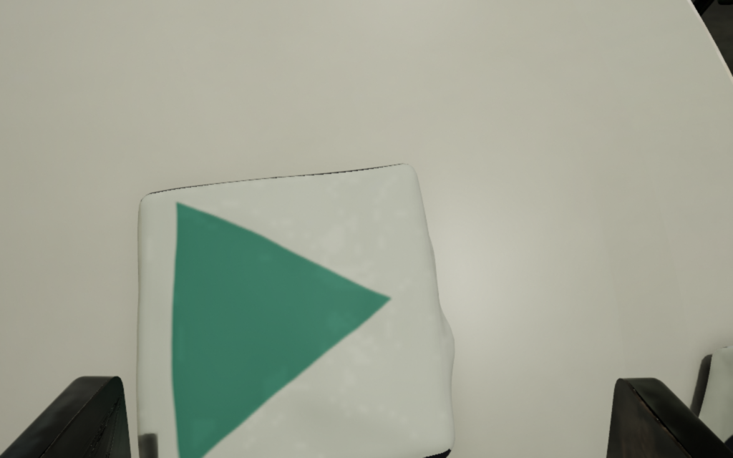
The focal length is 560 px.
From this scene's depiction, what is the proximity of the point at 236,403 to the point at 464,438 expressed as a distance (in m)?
0.11

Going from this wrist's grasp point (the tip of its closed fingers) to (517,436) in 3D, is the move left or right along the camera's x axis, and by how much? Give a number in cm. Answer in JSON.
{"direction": "right", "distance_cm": 5.6}

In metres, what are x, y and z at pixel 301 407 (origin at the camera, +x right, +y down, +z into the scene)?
(-0.015, 0.042, 0.132)

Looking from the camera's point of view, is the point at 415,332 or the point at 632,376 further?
the point at 632,376

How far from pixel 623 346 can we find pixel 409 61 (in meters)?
0.15

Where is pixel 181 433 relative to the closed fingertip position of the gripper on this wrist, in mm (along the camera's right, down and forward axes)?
(-44, 18, 21)

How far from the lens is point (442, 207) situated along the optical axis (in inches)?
9.26

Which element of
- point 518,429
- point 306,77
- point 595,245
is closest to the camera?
point 518,429

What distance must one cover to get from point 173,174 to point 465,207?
0.411 ft

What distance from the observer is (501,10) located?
0.27 m

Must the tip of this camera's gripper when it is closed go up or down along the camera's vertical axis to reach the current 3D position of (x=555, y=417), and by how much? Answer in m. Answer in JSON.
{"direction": "down", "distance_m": 0.040}

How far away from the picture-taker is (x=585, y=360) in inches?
8.51

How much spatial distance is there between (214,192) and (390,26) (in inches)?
5.89

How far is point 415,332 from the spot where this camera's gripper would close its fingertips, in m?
0.03

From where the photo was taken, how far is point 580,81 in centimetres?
25.4

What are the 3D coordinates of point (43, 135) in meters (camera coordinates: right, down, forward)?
(-0.142, -0.041, 0.244)

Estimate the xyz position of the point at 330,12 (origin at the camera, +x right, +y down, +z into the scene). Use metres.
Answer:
(-0.017, -0.103, 0.265)

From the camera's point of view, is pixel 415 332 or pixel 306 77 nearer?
pixel 415 332

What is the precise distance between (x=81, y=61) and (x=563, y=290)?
235 mm

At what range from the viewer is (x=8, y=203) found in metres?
0.23

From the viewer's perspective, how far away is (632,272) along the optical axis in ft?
0.74

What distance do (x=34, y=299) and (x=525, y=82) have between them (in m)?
0.23

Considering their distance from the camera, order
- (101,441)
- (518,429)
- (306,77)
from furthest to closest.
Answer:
(306,77)
(518,429)
(101,441)

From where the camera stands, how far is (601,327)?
0.722ft

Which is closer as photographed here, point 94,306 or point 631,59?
point 94,306

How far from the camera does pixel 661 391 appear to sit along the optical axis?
8.9cm

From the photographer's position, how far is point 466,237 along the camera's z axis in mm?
231
